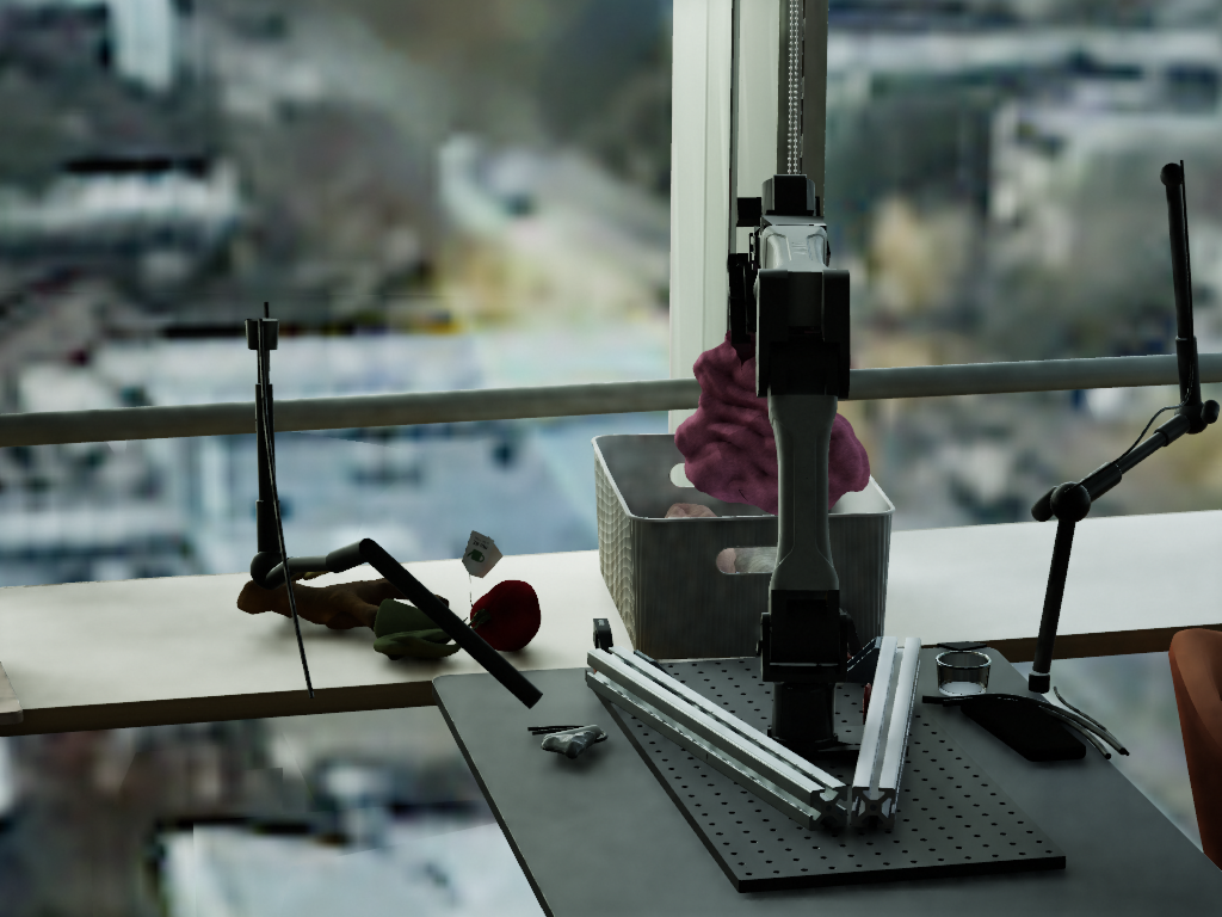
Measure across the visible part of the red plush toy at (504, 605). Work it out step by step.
Physical size ≈ 7.7 cm
Edges: (504, 580), (504, 651)
Size in pixels = 651 − 580 = 71 px
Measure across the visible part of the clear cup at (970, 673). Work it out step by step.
Physical size ≈ 5.3 cm
Edges: (937, 673), (989, 673)
Size in pixels = 989 − 937 = 52 px
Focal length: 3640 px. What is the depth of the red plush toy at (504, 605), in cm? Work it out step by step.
Depth = focal length × physical size ÷ size in pixels = 3640 × 7.7 ÷ 71 = 394.8 cm
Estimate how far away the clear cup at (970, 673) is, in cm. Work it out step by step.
Depth = focal length × physical size ÷ size in pixels = 3640 × 5.3 ÷ 52 = 371.0 cm
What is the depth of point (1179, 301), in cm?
382.2
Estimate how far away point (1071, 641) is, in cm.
400.6
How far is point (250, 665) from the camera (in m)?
3.871
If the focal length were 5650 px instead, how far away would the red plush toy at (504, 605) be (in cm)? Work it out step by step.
Depth = focal length × physical size ÷ size in pixels = 5650 × 7.7 ÷ 71 = 612.7 cm
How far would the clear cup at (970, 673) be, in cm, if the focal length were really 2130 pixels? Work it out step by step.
Depth = focal length × physical size ÷ size in pixels = 2130 × 5.3 ÷ 52 = 217.1 cm
